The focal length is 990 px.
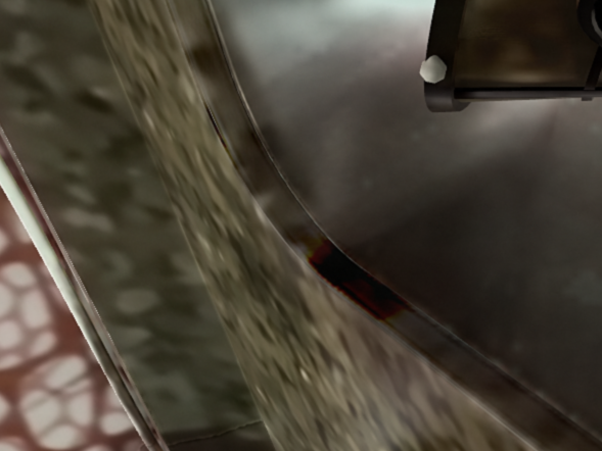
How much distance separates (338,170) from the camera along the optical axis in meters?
0.350

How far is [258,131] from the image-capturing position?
0.348 metres

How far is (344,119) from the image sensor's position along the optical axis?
1.164ft

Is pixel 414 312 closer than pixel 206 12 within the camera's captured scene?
Yes

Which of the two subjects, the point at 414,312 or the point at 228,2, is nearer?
the point at 414,312

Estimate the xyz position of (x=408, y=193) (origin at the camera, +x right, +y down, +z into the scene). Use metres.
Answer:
(0.037, -0.011, 0.344)

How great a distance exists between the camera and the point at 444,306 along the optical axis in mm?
297

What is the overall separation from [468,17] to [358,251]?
0.403ft

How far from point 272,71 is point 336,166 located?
0.131 ft

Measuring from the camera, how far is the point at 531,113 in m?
0.352

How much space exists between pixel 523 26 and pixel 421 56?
13.9 centimetres

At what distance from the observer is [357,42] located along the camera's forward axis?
0.355m

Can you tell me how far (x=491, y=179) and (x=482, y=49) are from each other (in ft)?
0.369

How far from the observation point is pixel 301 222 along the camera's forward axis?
0.340 m

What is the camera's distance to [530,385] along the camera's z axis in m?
0.262

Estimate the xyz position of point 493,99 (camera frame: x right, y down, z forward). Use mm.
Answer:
(50, -33, 259)

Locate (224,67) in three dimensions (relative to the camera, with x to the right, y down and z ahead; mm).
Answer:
(-26, -53, 336)

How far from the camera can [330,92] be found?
35.4cm

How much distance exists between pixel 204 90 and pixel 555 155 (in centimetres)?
12.0
